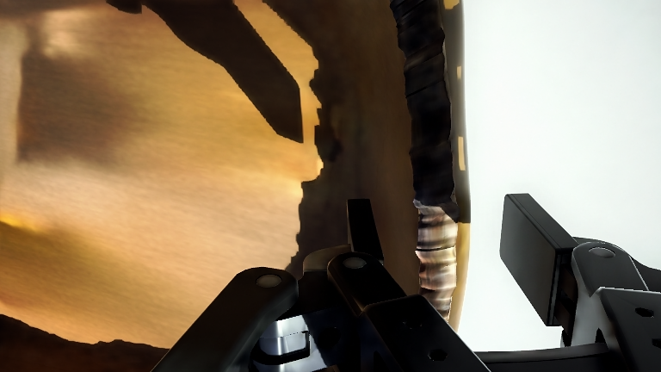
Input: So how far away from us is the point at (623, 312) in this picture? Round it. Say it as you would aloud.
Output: ten centimetres
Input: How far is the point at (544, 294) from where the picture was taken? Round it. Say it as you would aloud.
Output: fourteen centimetres
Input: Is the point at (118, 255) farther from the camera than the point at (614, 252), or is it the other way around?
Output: the point at (118, 255)
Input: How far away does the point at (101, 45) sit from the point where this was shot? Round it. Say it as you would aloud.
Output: twenty-two centimetres
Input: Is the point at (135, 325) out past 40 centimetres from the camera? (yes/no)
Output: no
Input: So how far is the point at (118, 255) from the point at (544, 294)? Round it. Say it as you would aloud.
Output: nineteen centimetres
